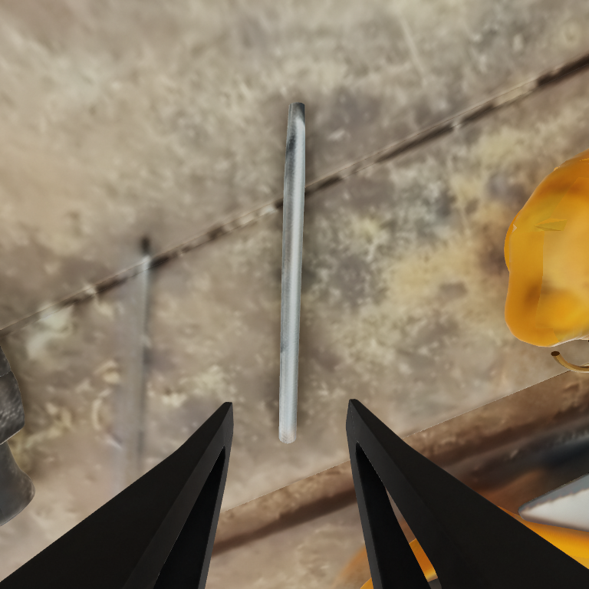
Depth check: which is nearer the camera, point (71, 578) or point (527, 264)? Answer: Point (71, 578)
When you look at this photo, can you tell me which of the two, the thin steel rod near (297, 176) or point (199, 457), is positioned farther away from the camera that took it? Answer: The thin steel rod near (297, 176)
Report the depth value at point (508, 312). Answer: Approximately 0.108 m
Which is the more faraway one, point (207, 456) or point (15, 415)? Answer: Point (15, 415)
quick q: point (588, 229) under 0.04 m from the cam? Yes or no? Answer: No
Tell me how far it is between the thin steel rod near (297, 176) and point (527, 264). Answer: Approximately 0.088 m
